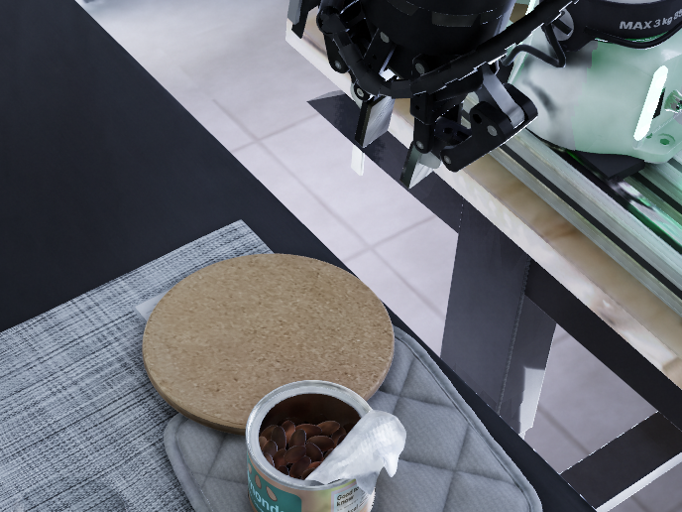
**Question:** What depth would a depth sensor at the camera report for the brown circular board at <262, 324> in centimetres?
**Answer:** ~101.3 cm.

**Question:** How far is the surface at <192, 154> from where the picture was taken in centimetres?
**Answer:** ~117.2 cm.

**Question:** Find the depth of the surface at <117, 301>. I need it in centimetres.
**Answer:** ~104.4 cm.

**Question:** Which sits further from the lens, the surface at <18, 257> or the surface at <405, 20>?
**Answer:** The surface at <18, 257>.

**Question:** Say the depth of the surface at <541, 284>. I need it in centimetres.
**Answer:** ~119.4 cm.

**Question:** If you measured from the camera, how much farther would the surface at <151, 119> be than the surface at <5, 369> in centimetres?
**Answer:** ~21.1 cm.

